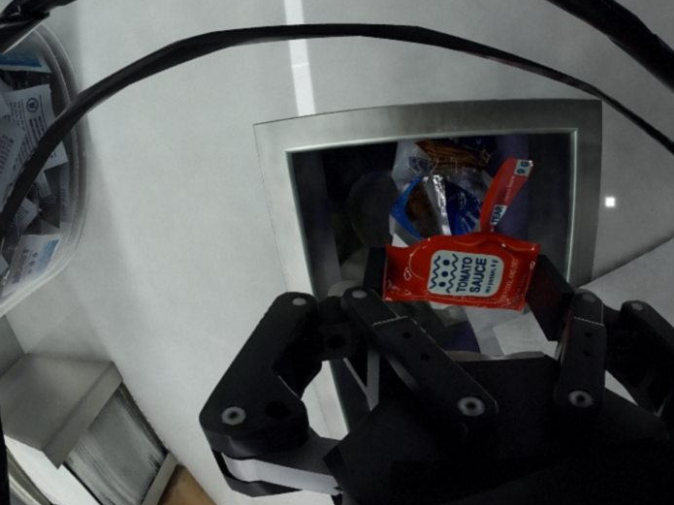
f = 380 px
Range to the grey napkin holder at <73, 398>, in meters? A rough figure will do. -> 0.25m
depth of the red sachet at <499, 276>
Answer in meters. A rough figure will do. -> 0.15m
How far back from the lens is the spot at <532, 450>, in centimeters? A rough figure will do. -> 6cm
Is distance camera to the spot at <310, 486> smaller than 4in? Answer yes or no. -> yes
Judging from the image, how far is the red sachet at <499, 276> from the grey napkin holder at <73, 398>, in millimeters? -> 325mm
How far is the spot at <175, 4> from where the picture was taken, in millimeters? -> 171mm
